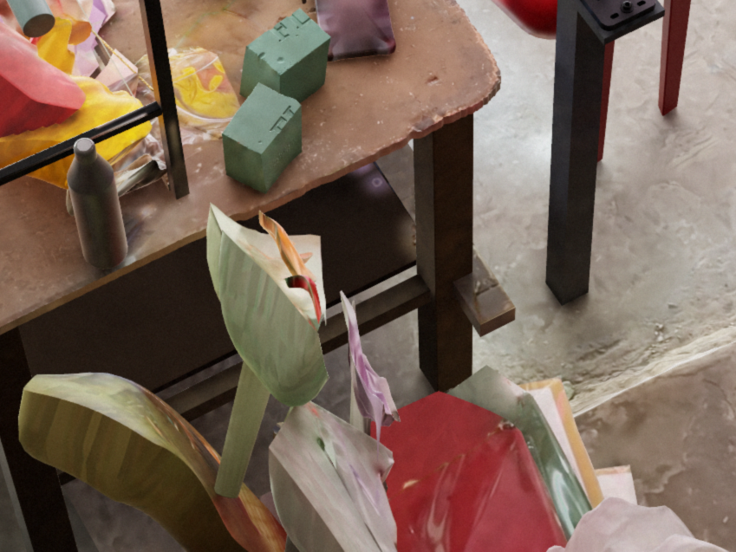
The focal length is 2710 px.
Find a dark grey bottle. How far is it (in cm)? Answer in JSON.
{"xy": [87, 174], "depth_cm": 272.5}
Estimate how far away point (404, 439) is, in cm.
321.1
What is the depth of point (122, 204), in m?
2.912
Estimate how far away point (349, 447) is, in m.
2.758
